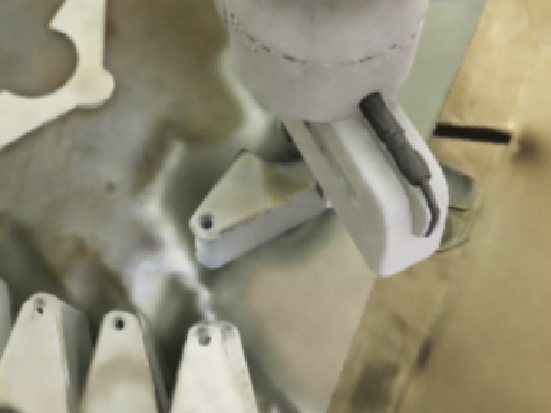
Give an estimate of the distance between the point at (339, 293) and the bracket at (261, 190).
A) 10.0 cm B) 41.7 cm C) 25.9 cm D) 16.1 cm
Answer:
A)
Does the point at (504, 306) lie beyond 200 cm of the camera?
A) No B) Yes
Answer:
A)
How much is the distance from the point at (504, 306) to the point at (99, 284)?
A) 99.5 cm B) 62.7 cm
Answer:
A)
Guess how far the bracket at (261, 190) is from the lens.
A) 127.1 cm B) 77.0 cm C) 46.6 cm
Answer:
C)
